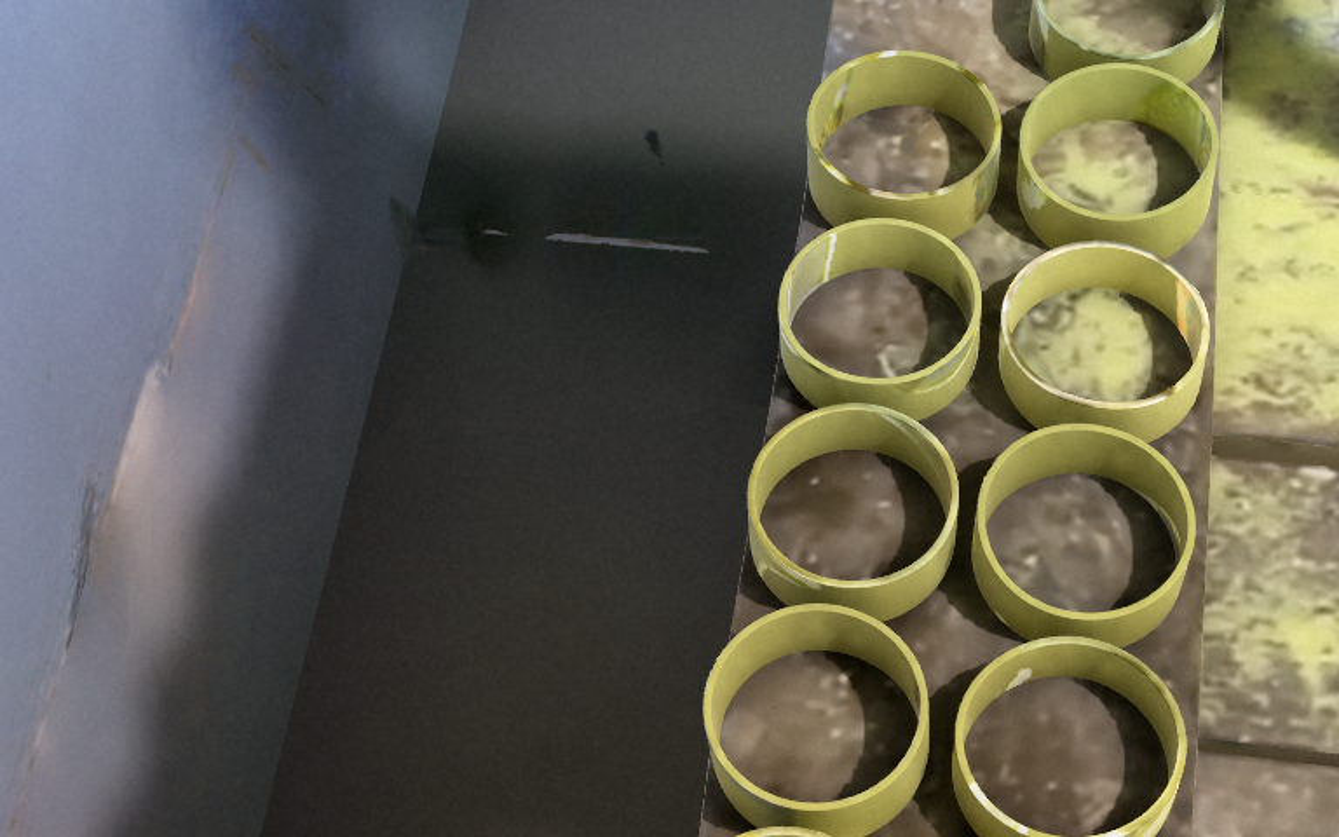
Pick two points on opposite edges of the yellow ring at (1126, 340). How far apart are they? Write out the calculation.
Physical size ≈ 5.1 cm
Opposite edges: (1000, 324), (1206, 351)
Size in pixels = √((1206 − 1000)² + (351 − 324)²) = 208 px
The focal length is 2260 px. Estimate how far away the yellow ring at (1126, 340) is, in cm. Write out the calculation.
Depth = focal length × physical size ÷ size in pixels = 2260 × 5.1 ÷ 208 = 55.4 cm
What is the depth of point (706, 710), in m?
0.517
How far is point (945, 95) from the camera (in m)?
0.620
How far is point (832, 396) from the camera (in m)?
0.571
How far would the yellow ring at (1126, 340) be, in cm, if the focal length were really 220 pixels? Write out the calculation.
Depth = focal length × physical size ÷ size in pixels = 220 × 5.1 ÷ 208 = 5.4 cm
